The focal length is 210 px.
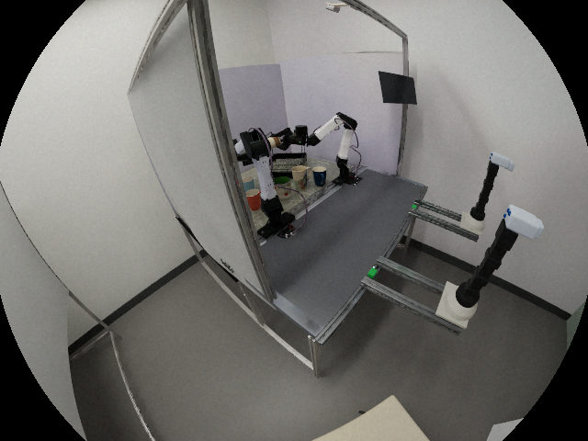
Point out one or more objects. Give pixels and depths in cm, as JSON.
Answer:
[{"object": "beige cup", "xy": [299, 179], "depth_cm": 122.1}]

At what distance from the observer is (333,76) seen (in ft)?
4.087

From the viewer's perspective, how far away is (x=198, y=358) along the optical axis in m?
1.139

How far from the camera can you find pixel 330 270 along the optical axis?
0.767m

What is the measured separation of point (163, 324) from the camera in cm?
135.5

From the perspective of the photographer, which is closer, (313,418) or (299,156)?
(313,418)

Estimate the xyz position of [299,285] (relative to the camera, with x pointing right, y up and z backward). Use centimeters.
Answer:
(1.8, -23.3, -72.8)

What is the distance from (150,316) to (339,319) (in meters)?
1.724

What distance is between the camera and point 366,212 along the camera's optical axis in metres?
1.032

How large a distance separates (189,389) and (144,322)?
785 millimetres

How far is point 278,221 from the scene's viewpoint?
0.967 metres

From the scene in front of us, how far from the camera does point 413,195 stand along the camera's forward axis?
1124mm

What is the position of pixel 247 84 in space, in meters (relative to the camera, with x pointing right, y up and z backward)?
(-0.360, 1.052, -1.360)

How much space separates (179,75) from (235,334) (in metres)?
1.503

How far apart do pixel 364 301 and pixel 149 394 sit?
1766mm

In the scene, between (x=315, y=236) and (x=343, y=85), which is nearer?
(x=315, y=236)

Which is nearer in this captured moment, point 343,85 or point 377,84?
point 377,84

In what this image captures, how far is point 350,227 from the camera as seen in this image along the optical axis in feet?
3.128
